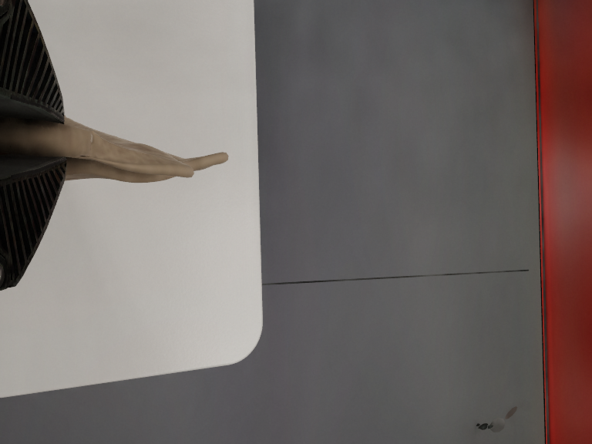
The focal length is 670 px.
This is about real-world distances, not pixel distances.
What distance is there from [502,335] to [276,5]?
1172mm

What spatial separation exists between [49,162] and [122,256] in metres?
0.410

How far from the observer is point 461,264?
1941 mm

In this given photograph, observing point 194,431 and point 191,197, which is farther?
point 194,431

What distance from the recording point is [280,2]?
5.336 feet

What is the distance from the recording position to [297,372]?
1.613 m

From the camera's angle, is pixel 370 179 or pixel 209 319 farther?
pixel 370 179

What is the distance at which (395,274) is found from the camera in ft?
5.905

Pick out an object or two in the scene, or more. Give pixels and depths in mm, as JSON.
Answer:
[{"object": "folded brown towel", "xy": [89, 148], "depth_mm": 202}]

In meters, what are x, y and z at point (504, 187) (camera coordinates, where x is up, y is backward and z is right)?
(0.105, -2.059, 0.640)

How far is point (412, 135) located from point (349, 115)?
0.221 meters

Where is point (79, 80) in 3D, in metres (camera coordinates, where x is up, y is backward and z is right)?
(0.119, -0.565, -0.183)

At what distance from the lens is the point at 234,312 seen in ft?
2.096

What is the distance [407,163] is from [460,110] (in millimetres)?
272

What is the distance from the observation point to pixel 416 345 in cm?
183.2

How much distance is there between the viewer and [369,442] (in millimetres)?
1729

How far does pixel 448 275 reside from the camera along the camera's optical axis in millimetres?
1910

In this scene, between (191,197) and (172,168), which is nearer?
(172,168)
